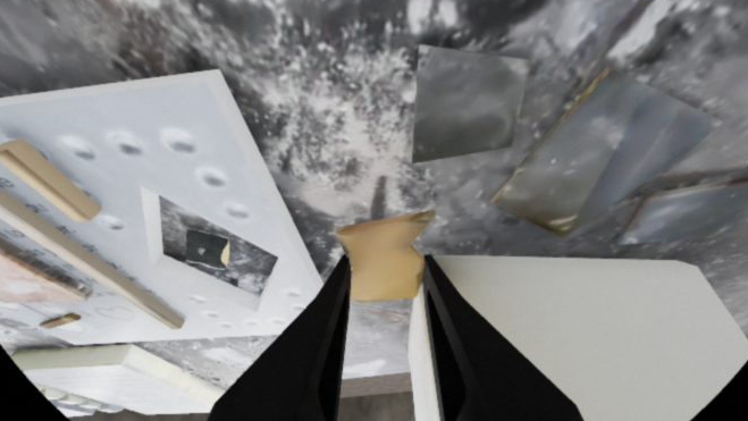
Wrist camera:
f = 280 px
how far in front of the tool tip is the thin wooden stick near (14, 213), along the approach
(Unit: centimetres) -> The axial distance from the jaws to the thin wooden stick near (14, 213) is 2.3 centimetres.
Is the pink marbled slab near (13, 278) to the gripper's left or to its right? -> Relative to my fingers, the pink marbled slab near (13, 278) is on my left.
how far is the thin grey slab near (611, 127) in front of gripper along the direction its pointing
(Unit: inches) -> For the fingertips to be even with the thin grey slab near (611, 127), the arm must advance 1.4 inches.
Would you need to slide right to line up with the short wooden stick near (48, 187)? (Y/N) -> N.
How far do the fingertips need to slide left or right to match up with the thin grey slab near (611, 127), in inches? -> Centering the tool tip on the thin grey slab near (611, 127) calls for a sideways translation of 4.2 inches to the right.
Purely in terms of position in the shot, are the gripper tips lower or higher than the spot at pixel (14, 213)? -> The gripper tips are lower in the shot.
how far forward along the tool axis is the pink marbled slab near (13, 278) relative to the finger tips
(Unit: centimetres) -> To be level with the pink marbled slab near (13, 278), the gripper must still advance 3.0 centimetres.
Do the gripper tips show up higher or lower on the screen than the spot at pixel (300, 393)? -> In the picture, the gripper tips appear higher than the spot at pixel (300, 393).
